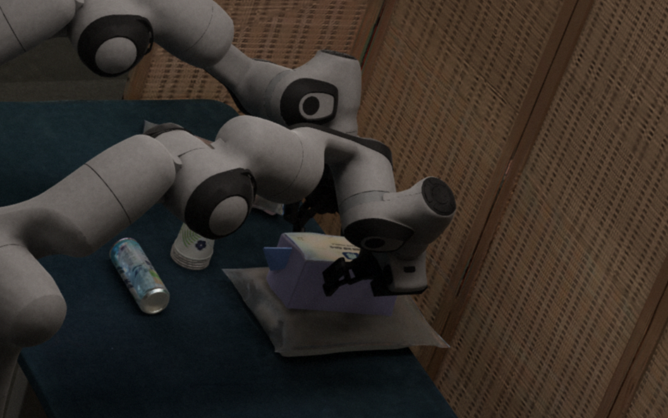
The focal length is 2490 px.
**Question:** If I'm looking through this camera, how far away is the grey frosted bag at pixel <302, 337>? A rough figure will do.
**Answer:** Approximately 14 feet.

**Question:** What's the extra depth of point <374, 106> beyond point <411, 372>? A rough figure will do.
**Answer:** by 2 feet

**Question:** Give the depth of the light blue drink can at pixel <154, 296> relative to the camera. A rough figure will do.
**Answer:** 14 feet from the camera.

